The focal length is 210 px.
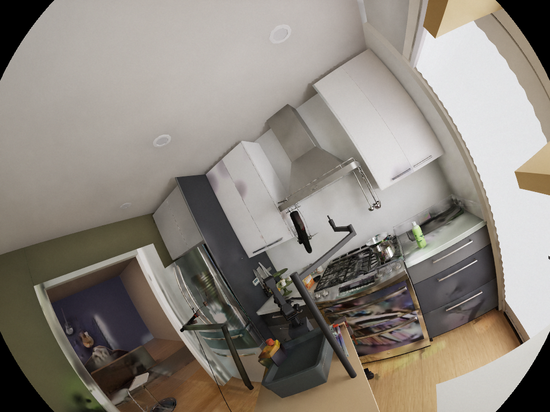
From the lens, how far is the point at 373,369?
130.3cm

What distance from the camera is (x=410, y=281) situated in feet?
3.827

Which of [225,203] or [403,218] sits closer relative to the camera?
[403,218]

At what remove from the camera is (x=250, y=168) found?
2001mm

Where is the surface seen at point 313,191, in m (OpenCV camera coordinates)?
(0.303, -0.111, 1.601)

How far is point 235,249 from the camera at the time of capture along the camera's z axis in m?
2.121

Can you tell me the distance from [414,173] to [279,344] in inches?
69.47

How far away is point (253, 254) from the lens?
85.48 inches

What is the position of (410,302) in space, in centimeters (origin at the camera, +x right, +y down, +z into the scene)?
(98.5, 70.0, 117.7)

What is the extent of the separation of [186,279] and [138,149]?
52.96 inches

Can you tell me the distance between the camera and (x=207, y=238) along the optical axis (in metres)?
1.897

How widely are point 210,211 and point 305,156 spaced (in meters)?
1.109

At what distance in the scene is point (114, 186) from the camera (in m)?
1.429

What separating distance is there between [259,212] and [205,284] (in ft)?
2.896

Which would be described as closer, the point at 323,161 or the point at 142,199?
the point at 323,161

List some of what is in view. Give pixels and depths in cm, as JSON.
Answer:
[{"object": "drawer", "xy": [432, 263], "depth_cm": 112.5}, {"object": "refrigerator door", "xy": [201, 263], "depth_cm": 178.7}, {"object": "white cabinet door", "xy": [393, 103], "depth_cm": 131.5}]

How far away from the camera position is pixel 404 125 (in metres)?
1.312

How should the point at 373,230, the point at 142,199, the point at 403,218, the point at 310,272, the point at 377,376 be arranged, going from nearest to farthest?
1. the point at 310,272
2. the point at 377,376
3. the point at 403,218
4. the point at 373,230
5. the point at 142,199
